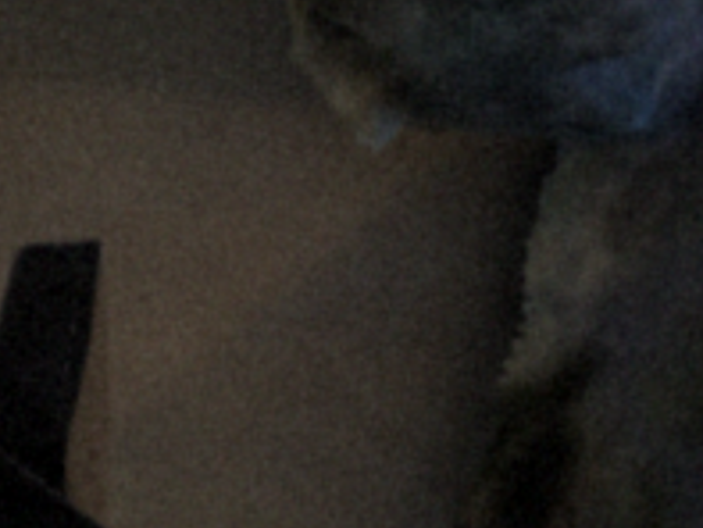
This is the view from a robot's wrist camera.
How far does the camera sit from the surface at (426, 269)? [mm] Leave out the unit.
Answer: 294
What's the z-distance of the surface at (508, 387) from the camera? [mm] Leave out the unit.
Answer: 276
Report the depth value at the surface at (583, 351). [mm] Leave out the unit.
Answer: 272
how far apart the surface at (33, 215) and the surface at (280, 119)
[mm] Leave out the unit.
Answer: 43
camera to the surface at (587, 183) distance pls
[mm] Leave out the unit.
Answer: 274
